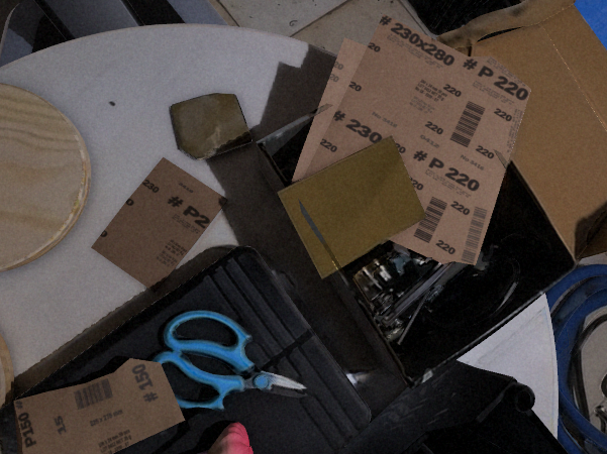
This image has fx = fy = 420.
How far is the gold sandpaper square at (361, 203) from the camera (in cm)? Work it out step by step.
Real size: about 12.9 cm
Endpoints: (299, 236), (411, 178)
Size in the image = sqrt((411 - 299)^2 + (236 - 178)^2) = 126 px
Depth = focal length * real size / size in the image = 420 * 12.9 / 126 = 43.0 cm
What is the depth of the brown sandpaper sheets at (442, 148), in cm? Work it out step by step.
Real size: about 18.7 cm
Endpoints: (340, 103), (503, 176)
Size in the image = sqrt((503 - 340)^2 + (176 - 103)^2) = 179 px
Depth = focal length * real size / size in the image = 420 * 18.7 / 179 = 43.9 cm
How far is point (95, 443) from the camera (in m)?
0.371
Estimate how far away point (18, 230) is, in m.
0.427
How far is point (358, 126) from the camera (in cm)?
42.0
